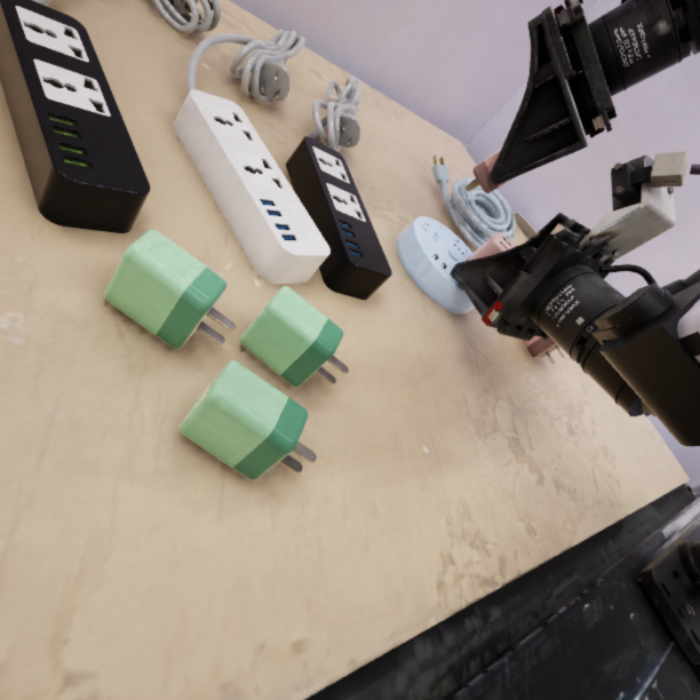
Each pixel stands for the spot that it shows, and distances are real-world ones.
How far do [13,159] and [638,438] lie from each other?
0.700 m

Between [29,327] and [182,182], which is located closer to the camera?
[29,327]

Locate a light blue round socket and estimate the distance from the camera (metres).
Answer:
(432, 239), 0.497 metres

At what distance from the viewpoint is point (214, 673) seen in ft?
0.604

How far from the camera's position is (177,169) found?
1.138 ft

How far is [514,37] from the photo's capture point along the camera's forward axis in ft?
2.713

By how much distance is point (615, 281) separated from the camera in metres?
0.797

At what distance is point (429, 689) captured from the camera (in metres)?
0.250

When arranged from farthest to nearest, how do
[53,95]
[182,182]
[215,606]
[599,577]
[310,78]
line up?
[310,78], [599,577], [182,182], [53,95], [215,606]

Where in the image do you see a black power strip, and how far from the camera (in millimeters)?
(49,104), 257 millimeters

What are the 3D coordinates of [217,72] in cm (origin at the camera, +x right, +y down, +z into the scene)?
(-12.8, -26.9, 47.3)

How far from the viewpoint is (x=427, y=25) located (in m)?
0.750

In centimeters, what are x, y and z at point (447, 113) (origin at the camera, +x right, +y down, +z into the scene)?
(18.2, -44.2, 91.7)

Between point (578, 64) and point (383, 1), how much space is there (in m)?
0.427

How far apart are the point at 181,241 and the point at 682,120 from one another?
795mm

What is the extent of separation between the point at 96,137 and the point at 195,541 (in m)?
0.219

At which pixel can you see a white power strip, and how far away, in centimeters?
[208, 141], 34.9 centimeters

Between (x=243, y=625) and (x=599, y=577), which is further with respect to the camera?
(x=599, y=577)

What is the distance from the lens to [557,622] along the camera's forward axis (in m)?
0.318

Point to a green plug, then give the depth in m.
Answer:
(281, 348), 0.277 m

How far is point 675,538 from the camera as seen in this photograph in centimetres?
53.6
